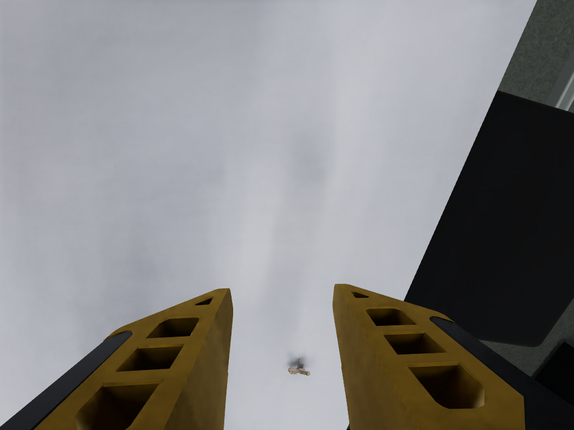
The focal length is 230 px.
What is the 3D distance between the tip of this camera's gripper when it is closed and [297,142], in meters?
0.081

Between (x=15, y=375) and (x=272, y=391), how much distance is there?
0.616ft

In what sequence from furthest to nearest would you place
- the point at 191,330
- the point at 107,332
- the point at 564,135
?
1. the point at 564,135
2. the point at 107,332
3. the point at 191,330

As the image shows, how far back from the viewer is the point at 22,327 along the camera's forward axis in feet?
0.514

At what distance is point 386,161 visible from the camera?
5.37 inches

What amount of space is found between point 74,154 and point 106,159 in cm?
1.6

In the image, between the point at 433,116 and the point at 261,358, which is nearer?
the point at 433,116

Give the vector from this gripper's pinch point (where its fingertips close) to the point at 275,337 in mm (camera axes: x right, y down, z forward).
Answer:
(-7, 59, 79)

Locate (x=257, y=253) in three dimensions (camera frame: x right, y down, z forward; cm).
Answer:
(-1.9, 2.5, 15.0)

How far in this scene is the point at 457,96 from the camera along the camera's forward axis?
128mm

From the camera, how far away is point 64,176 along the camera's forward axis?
0.129 m

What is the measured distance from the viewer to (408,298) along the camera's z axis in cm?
38.7

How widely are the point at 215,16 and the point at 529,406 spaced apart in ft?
0.531

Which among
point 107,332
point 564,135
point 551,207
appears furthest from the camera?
point 551,207

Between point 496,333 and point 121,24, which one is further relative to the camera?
point 496,333

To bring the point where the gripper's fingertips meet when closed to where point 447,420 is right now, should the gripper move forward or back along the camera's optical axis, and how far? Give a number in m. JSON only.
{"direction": "back", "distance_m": 0.057}

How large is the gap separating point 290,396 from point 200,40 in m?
0.251

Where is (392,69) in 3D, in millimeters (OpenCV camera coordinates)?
(55, -76, 122)

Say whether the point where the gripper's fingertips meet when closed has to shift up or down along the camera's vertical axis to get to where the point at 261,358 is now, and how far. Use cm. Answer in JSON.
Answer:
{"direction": "down", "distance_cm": 7.8}

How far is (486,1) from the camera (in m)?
0.115

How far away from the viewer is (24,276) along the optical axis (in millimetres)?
145

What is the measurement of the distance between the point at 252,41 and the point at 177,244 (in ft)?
0.392

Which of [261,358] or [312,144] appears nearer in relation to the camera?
[312,144]

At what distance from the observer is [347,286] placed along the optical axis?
8.6cm

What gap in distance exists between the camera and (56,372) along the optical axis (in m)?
0.170

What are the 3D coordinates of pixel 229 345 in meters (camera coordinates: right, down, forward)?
(-0.021, 0.048, 0.086)

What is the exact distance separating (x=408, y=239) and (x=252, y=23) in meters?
0.151
